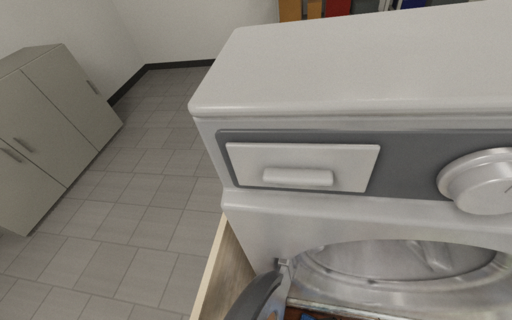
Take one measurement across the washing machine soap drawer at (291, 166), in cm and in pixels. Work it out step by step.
Real size ≈ 9.6 cm
Opposite edges: (232, 166), (373, 168)
Size in the image = √((373 - 232)² + (168 - 166)²) = 141 px
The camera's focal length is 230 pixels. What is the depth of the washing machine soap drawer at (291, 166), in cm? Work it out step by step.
Depth = focal length · real size / size in the image = 230 · 9.6 / 141 = 15.7 cm
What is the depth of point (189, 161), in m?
2.006
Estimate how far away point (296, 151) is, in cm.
14.7
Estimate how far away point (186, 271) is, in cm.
136.7
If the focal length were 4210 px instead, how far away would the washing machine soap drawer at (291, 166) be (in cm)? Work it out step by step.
Depth = focal length · real size / size in the image = 4210 · 9.6 / 141 = 286.6 cm
